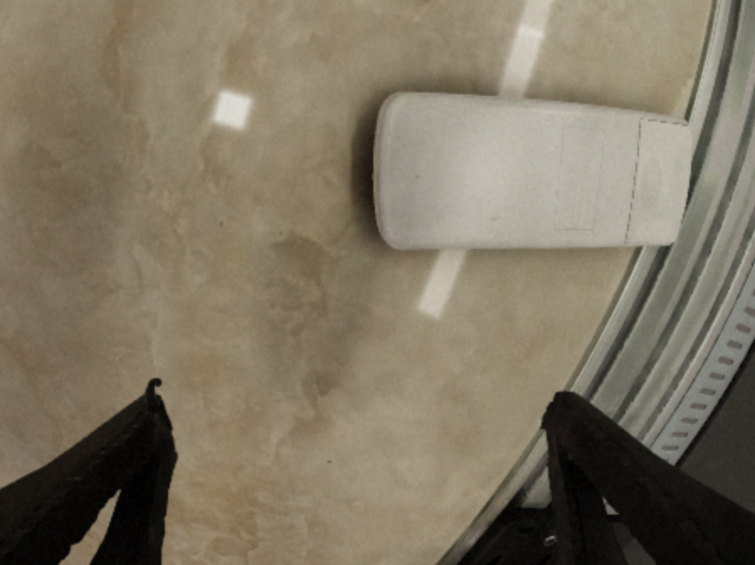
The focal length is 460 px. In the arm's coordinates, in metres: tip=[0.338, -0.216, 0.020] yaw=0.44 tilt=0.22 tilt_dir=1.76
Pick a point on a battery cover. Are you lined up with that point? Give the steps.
Battery cover: at (668, 147)
Where the gripper would land: (347, 273)
Error right in the picture ≈ 0.124 m
Error up in the picture ≈ 0.055 m
Picture right, in the arm's axes = (cos(yaw), sin(yaw)) = (cos(0.44), sin(0.44)) = (0.905, 0.426)
Picture up, in the arm's axes = (-sin(yaw), cos(yaw)) = (-0.426, 0.905)
Move = error right · picture right + error up · picture up = 0.124 · (0.905, 0.426) + 0.055 · (-0.426, 0.905) = (0.089, 0.103) m
Goal = tip + move = (0.338, -0.216) + (0.089, 0.103) = (0.427, -0.113) m
Length of the move = √(0.089² + 0.103²) = 0.136 m
Lined up (within 0.02 m)? 0.136 ≥ 0.02, so no
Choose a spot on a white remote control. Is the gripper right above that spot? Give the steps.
White remote control: at (535, 153)
Where the gripper would land: (347, 273)
Error right in the picture ≈ 0.064 m
Error up in the picture ≈ 0.049 m
Picture right, in the arm's axes = (cos(yaw), sin(yaw)) = (cos(0.44), sin(0.44)) = (0.905, 0.426)
Picture up, in the arm's axes = (-sin(yaw), cos(yaw)) = (-0.426, 0.905)
Move = error right · picture right + error up · picture up = 0.064 · (0.905, 0.426) + 0.049 · (-0.426, 0.905) = (0.037, 0.072) m
Goal = tip + move = (0.338, -0.216) + (0.037, 0.072) = (0.375, -0.144) m
Length of the move = √(0.037² + 0.072²) = 0.081 m
Lined up (within 0.02 m)? 0.081 ≥ 0.02, so no
